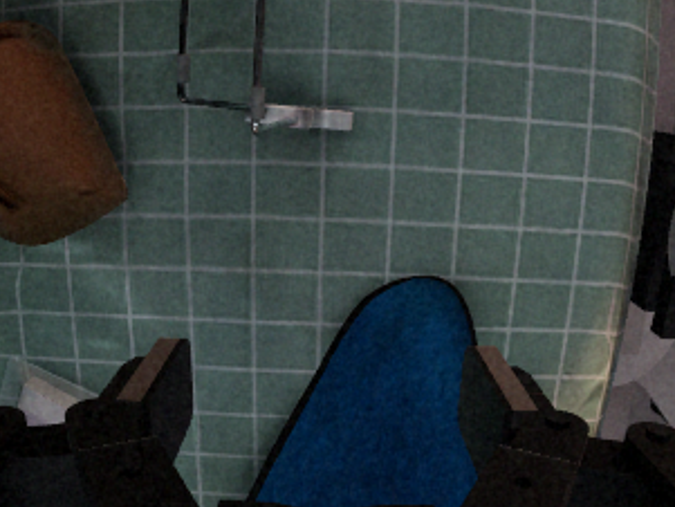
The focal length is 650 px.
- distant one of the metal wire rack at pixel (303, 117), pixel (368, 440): Pixel (368, 440)
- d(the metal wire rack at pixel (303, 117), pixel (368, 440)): 9.3 inches
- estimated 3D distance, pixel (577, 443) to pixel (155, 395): 3.1 inches
